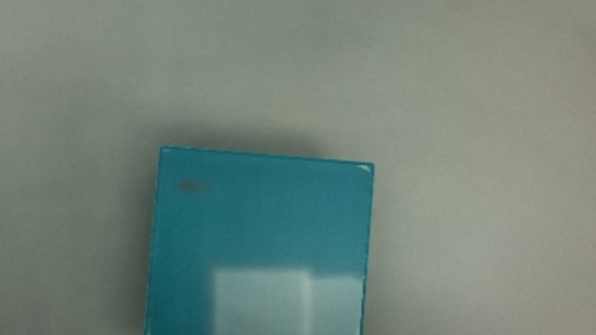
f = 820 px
In this image, the depth of the blue block seen at (271, 256) is roughly 14.7cm.
In this image, the depth of the point at (159, 204) is roughly 14.5cm.
The depth of the point at (389, 82) is 19.2cm.
The camera is separated from the point at (500, 232) by 19.3cm.
Measured point to point, the blue block seen at (271, 256) and the point at (488, 124) are 7.3cm apart.
Between the point at (389, 82) and the point at (503, 214), the distance is 4.0cm.
